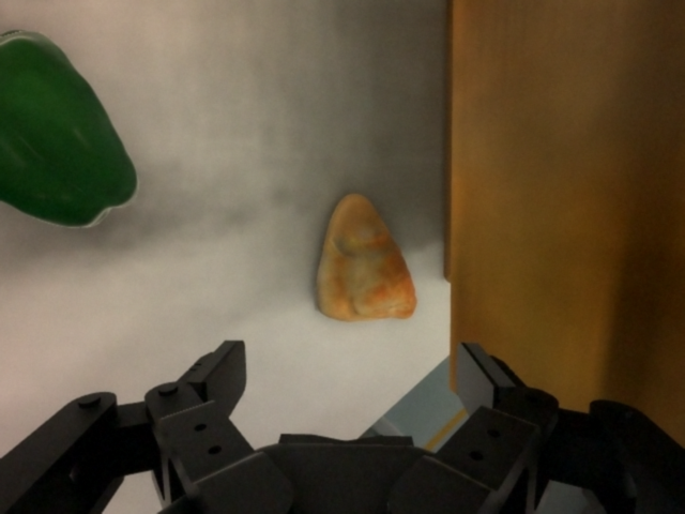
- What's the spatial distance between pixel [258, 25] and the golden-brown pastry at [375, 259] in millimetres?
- 206 mm
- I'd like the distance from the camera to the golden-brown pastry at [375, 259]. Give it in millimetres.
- 326 mm
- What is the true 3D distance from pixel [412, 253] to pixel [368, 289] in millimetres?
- 93 mm
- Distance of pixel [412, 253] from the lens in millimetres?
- 394 mm
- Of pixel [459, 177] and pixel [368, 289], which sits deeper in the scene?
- pixel [368, 289]
